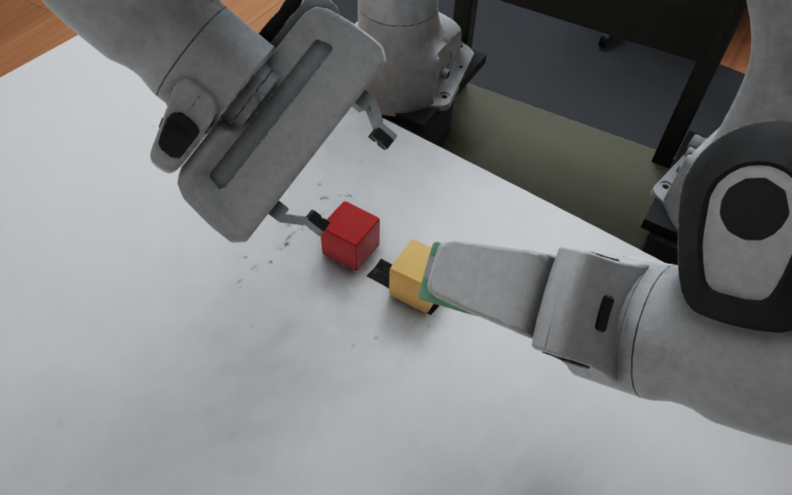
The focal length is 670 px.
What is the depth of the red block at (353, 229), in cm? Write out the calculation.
Physical size ≈ 6.5 cm
Endpoints: (337, 262), (364, 210)
Size in pixels = √((364 − 337)² + (262 − 210)²) = 59 px
Distance from the camera = focal length × physical size / size in pixels = 670 × 6.5 / 59 = 73.8 cm
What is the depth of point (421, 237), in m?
0.766
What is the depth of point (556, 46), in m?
2.306
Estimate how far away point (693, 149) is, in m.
0.861
